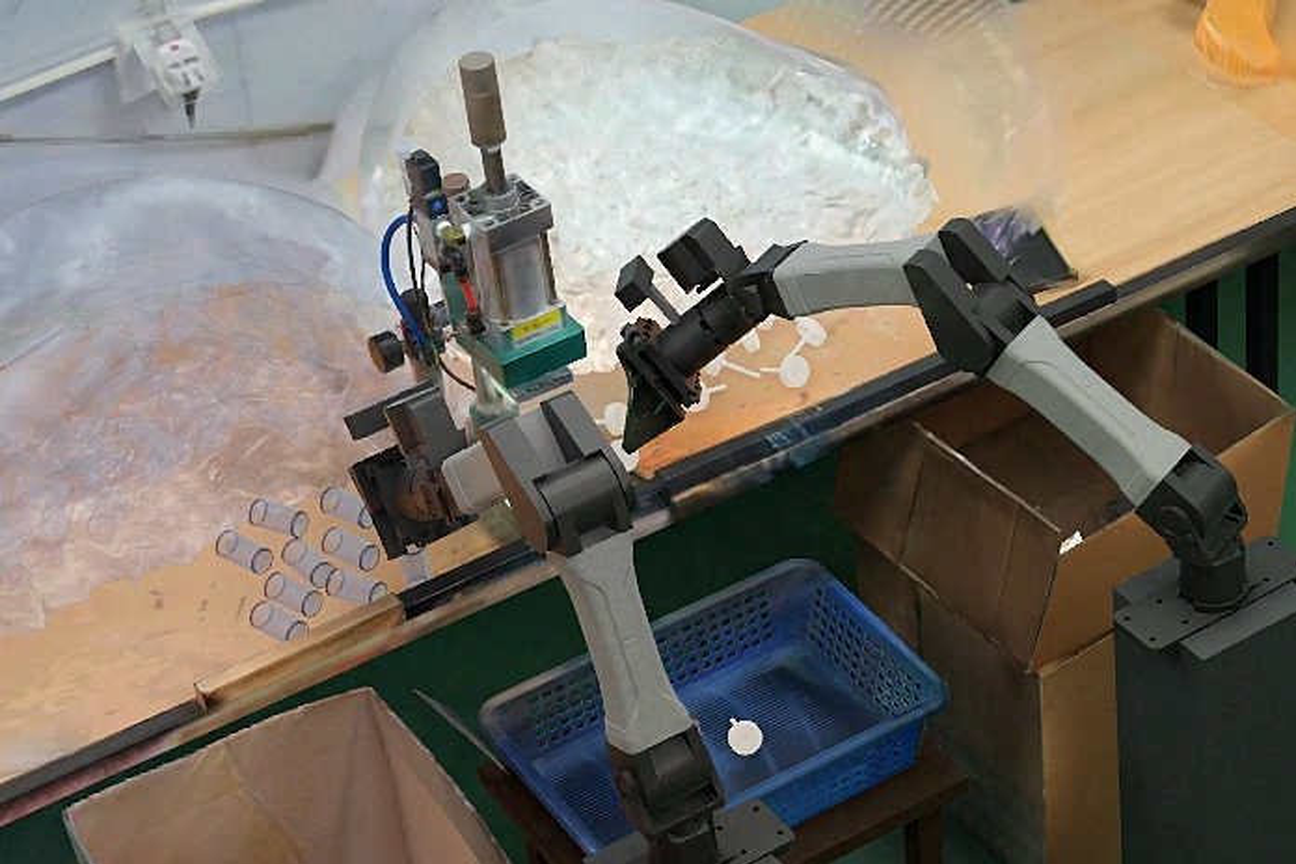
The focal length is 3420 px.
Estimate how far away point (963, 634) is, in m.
3.764
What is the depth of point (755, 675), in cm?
360.3
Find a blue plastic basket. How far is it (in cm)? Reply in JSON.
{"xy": [796, 755], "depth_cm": 350.6}
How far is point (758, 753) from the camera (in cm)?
351.2
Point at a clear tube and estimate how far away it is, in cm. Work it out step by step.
Location: (293, 593)
Edge pixels: (266, 581), (320, 608)
Apparent size = sqrt((320 - 266)**2 + (608 - 581)**2) = 60 px
Physical size ~ 6.2 cm
Distance from the camera = focal length * physical size / apparent size = 3420 * 6.2 / 60 = 353.4 cm
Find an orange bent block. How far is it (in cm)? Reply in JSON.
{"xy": [1226, 47], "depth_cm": 402.0}
